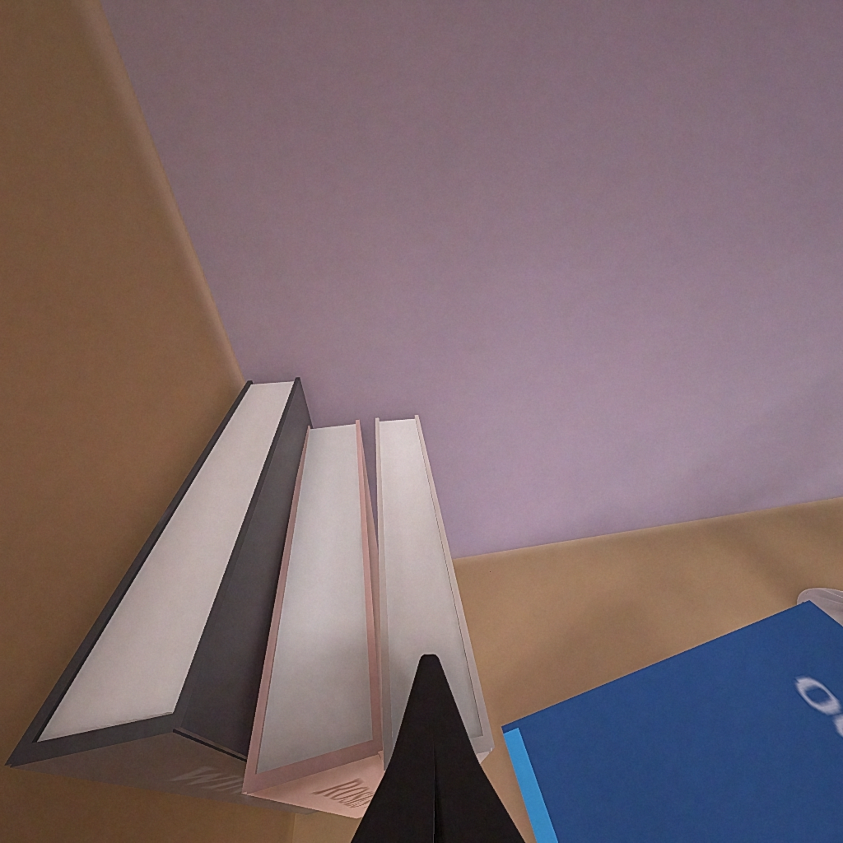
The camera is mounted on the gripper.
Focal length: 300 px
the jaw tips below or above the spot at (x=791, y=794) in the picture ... Above
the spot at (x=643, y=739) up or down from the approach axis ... Down
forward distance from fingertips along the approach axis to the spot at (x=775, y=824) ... 5 cm
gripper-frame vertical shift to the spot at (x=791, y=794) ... Down: 15 cm
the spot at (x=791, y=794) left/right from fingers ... Right: 20 cm
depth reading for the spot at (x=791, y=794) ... 17 cm
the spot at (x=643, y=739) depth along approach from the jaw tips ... 8 cm
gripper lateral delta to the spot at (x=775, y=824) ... Right: 19 cm
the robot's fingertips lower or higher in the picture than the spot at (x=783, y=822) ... Higher
